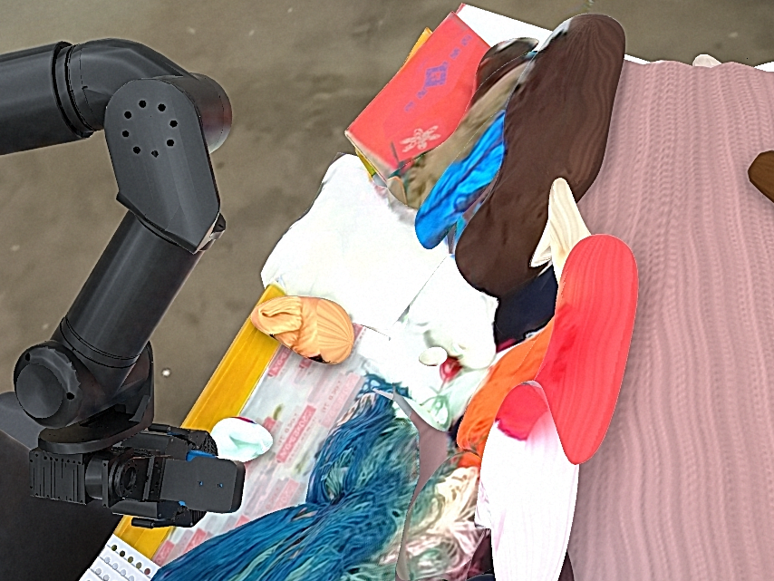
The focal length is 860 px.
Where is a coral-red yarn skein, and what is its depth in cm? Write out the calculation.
Location: (597, 328)
Endpoints: (550, 339), (627, 358)
Size in pixels = sqrt((627 - 550)^2 + (358 - 339)^2) = 79 px
Real size: about 8.2 cm
Distance from the camera = focal length * real size / size in pixels = 860 * 8.2 / 79 = 89.3 cm
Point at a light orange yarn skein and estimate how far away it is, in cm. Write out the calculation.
Location: (317, 319)
Endpoints: (264, 302), (352, 346)
Size in pixels = sqrt((352 - 264)^2 + (346 - 302)^2) = 98 px
Real size: about 13.9 cm
Distance from the camera = focal length * real size / size in pixels = 860 * 13.9 / 98 = 122.0 cm
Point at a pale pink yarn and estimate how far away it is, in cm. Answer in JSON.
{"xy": [531, 497], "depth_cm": 76.7}
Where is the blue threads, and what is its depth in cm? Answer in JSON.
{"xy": [305, 547], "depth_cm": 95.8}
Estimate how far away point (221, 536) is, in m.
1.042
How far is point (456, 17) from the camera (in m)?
1.410
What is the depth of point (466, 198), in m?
1.175
